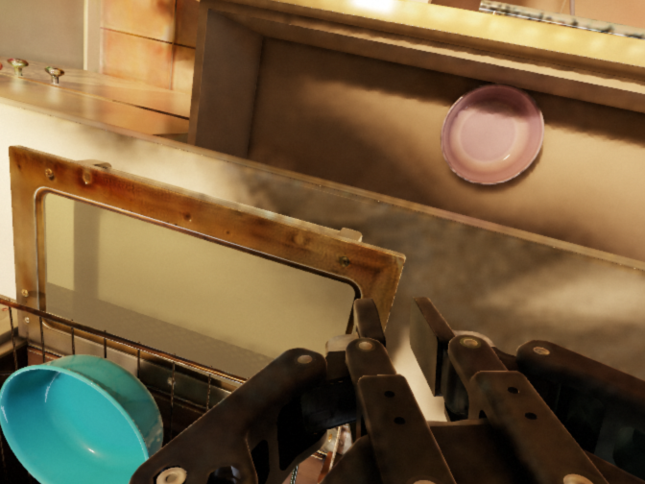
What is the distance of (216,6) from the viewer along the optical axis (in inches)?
17.01

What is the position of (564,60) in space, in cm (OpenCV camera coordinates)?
(21.0, -15.7, 36.4)

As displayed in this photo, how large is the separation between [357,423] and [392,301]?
0.688 feet

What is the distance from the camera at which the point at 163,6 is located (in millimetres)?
1313

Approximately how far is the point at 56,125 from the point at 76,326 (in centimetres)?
24.7

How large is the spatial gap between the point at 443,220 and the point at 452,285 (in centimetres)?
6.0

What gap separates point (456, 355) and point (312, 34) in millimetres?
420

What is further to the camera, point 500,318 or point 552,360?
point 500,318

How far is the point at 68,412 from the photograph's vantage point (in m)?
0.314

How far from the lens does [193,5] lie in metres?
1.289

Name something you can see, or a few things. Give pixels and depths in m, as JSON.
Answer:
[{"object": "oven wire rack", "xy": [211, 370], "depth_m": 0.268}, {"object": "blue bowl", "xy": [97, 451], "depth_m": 0.316}, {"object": "pale pink bowl", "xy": [481, 144], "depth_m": 0.534}]

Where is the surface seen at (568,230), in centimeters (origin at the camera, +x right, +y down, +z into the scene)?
(32.0, -1.4, 54.0)

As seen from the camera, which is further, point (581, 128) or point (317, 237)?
point (581, 128)

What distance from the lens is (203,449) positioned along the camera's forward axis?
0.083 m

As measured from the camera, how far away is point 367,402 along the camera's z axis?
91 mm

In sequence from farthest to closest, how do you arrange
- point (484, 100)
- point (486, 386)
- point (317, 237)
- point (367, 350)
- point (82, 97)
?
point (82, 97), point (484, 100), point (317, 237), point (367, 350), point (486, 386)

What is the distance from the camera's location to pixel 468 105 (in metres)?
0.522

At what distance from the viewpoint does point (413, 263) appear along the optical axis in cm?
37.4
